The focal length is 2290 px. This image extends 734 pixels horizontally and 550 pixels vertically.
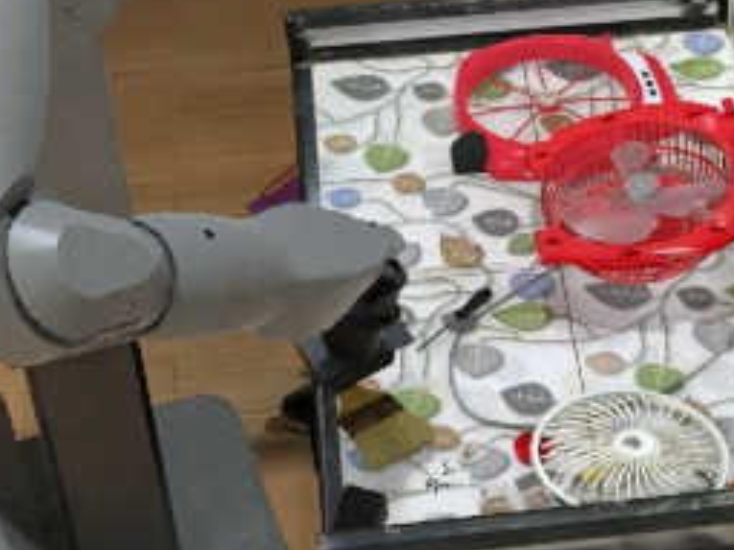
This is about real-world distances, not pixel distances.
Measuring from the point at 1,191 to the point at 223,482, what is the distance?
1.222 m

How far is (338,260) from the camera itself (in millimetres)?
1994

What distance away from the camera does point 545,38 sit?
2691mm

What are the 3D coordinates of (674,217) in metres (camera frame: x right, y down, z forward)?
(0.322, -0.061, 2.392)

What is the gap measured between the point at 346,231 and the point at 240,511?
34.67 inches

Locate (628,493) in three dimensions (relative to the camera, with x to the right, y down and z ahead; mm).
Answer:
(245, 206, 2142)

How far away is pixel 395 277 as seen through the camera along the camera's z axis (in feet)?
6.873

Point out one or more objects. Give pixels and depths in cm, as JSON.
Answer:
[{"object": "paint brush", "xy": [361, 407], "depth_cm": 226.2}, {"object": "white fan cage", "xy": [634, 450], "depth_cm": 218.1}, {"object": "red spoked ring", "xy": [473, 139], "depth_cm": 256.3}]

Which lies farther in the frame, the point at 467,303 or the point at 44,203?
the point at 467,303

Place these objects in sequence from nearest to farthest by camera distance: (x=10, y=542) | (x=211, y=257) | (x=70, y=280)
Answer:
1. (x=70, y=280)
2. (x=211, y=257)
3. (x=10, y=542)

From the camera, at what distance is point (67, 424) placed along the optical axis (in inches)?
100.38

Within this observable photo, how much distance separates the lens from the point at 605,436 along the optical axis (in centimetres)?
220.0

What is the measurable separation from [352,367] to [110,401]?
442 millimetres

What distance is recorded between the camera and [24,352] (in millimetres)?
1734

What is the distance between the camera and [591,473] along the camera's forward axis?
2165mm

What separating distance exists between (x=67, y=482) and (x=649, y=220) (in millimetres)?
725

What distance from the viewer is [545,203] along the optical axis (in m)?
2.436
